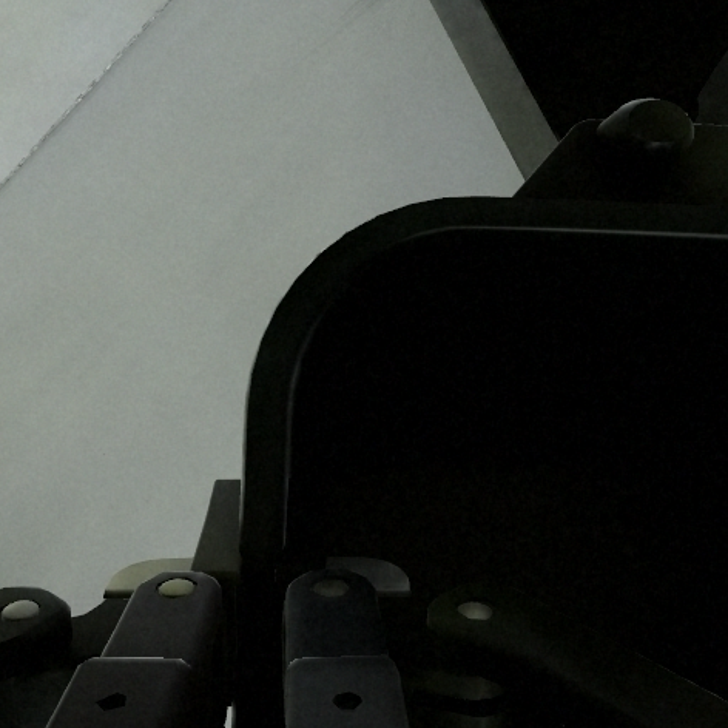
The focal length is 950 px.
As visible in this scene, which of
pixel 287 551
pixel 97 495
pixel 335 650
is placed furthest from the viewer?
pixel 97 495

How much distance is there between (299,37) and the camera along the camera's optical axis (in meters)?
0.484

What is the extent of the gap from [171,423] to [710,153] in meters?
0.406

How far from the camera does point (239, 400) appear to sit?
498mm

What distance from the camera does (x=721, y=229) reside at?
0.507 feet

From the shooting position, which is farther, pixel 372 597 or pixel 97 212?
pixel 97 212

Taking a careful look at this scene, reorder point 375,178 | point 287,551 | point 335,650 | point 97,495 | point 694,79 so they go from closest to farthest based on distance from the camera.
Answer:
point 335,650
point 287,551
point 375,178
point 97,495
point 694,79

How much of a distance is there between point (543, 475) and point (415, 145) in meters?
0.192

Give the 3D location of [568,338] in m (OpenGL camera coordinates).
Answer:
(0.044, 0.005, -0.207)

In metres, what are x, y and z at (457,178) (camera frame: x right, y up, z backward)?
(0.042, 0.083, -0.427)

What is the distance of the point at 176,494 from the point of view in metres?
0.522

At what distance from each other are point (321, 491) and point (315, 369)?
2.7cm

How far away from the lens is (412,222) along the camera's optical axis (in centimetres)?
15.0

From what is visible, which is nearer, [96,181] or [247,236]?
[247,236]

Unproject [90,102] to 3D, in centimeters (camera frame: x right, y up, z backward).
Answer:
(-16.9, 16.1, -58.1)

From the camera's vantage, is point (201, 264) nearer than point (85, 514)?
Yes

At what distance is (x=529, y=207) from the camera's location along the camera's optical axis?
152mm

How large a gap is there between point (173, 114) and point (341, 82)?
0.119 meters

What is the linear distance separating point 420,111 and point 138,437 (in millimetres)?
244

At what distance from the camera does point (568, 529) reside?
30.7 centimetres

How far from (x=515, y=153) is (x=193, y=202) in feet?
0.643

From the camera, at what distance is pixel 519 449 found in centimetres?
30.9

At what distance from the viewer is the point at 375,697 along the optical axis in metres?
0.094
